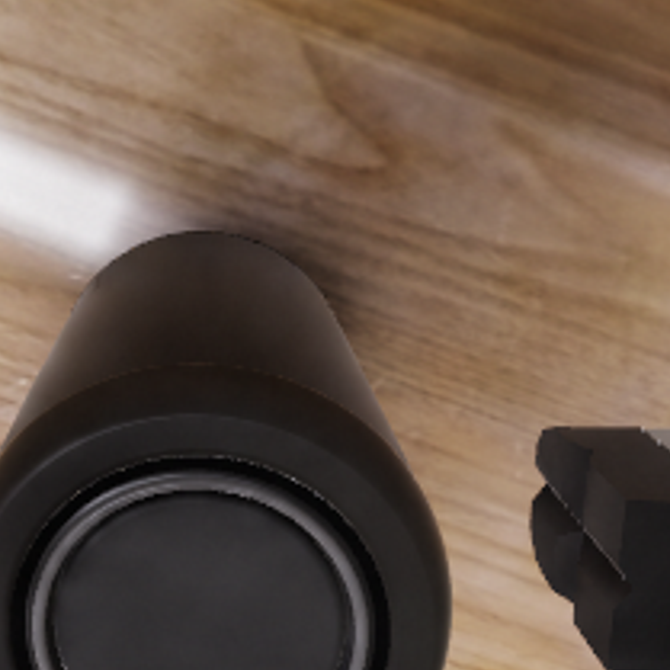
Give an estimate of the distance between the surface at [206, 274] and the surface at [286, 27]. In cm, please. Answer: 7
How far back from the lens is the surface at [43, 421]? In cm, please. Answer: 11
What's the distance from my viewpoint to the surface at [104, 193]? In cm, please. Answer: 19
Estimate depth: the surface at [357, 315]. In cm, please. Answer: 22
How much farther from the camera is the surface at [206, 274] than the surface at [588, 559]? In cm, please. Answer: 7
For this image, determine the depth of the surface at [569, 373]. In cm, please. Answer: 23
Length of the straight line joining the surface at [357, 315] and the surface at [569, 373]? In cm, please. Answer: 6
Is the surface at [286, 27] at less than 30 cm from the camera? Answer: yes
